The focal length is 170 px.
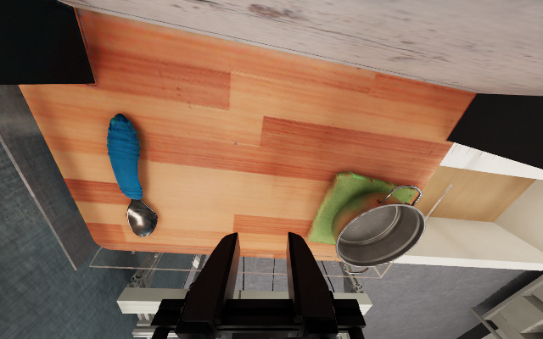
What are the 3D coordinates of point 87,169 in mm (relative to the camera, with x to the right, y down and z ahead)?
(-186, 0, 168)

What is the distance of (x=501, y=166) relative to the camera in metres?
0.205

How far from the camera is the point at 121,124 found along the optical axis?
0.468ft

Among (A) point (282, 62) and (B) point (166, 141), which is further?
(B) point (166, 141)

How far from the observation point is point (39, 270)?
7.81 inches

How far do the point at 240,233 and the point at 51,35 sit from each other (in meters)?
0.227

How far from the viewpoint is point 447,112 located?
0.530ft

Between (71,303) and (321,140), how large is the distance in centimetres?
41.6

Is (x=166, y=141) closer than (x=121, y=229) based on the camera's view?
Yes

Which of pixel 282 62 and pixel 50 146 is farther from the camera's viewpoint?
pixel 50 146

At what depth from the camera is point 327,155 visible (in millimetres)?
176

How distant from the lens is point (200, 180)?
18.1cm

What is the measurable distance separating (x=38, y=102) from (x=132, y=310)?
1.061 ft

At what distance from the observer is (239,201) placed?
19.7 cm

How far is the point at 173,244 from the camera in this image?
8.80 inches

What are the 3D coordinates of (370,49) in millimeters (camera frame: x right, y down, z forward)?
(52, -63, 87)

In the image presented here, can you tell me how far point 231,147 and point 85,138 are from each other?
13.3 cm
